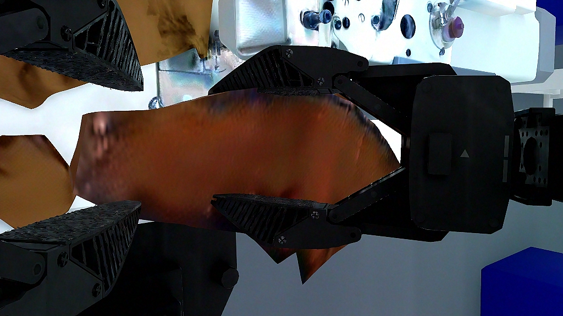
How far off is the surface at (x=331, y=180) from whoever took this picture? 32.1 centimeters, roughly.
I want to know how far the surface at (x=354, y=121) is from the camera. Its depth is about 31.9 centimeters.
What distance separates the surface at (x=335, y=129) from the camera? It's about 30.4 centimeters away.
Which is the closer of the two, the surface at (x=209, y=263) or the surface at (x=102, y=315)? The surface at (x=102, y=315) is closer to the camera.
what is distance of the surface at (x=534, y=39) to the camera I'd say 54.9 centimeters.
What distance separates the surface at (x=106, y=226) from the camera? 14.7 centimeters from the camera.
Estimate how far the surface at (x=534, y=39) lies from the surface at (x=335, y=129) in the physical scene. Around 41.3 centimeters, point to point.
